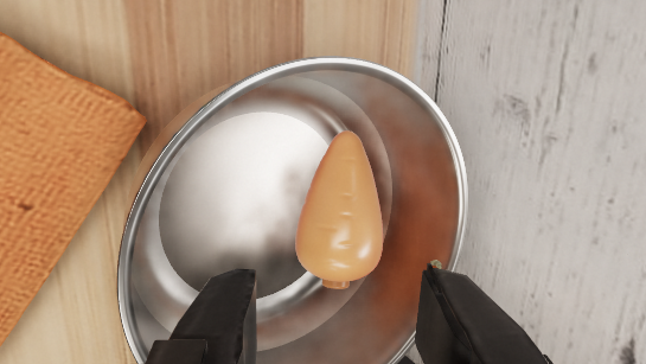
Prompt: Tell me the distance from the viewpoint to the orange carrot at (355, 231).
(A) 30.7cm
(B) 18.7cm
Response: (B) 18.7cm

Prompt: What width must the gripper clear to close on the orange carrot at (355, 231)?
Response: 2.9cm.

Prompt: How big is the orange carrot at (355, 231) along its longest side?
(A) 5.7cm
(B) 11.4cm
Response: (A) 5.7cm

